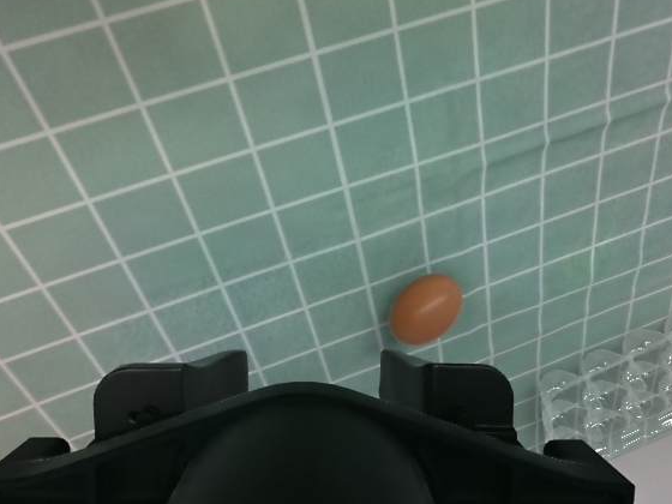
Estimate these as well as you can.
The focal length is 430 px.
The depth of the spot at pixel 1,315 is 246 mm.
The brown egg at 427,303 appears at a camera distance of 285 mm.
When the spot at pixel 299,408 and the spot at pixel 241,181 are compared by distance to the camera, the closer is the spot at pixel 299,408.
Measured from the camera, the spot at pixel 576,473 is 96 mm away.
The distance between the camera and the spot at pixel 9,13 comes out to 189 mm.
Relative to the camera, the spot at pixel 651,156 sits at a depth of 327 mm.
